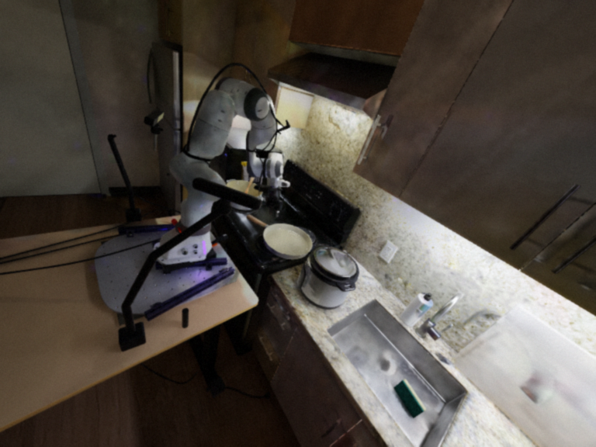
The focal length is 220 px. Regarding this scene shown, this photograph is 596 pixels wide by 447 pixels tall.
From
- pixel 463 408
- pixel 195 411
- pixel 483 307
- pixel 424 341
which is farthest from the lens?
pixel 195 411

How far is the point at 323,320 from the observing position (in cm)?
100.5

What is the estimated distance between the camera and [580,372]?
73.8 cm

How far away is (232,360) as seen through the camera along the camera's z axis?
1.545 metres

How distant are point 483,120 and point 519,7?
270mm

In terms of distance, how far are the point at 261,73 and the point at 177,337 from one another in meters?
1.623

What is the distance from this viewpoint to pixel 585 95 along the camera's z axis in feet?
1.677

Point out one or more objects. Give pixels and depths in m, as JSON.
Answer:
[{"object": "white soap bottle", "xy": [421, 302], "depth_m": 1.033}, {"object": "pan", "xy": [285, 237], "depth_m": 1.322}, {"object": "cupboard door", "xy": [434, 59], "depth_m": 0.728}]

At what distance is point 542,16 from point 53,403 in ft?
4.964

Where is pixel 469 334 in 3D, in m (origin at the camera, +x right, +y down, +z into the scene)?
(0.793, 0.516, 1.015)

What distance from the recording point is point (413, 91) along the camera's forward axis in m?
0.791

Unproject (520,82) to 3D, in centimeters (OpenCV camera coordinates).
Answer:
(59.6, -37.7, 58.7)

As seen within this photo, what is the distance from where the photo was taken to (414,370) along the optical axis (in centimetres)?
107.3

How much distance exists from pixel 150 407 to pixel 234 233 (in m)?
1.084

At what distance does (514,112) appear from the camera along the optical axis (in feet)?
1.981

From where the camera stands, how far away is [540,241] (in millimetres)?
598

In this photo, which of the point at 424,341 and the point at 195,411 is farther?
the point at 195,411

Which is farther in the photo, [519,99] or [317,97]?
[317,97]
